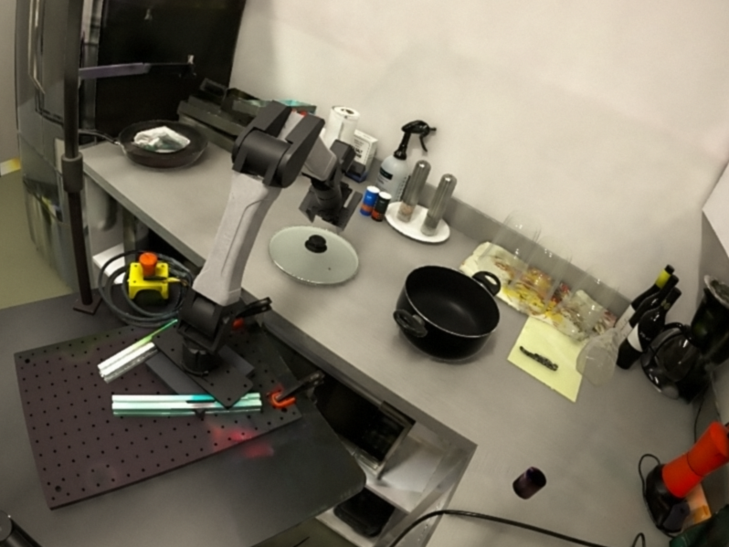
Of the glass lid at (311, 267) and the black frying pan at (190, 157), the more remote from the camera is the black frying pan.
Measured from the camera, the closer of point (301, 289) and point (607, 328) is point (301, 289).
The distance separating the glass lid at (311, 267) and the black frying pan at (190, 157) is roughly 585 mm.
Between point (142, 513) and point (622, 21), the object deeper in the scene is point (622, 21).
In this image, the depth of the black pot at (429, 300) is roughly 1157 mm.
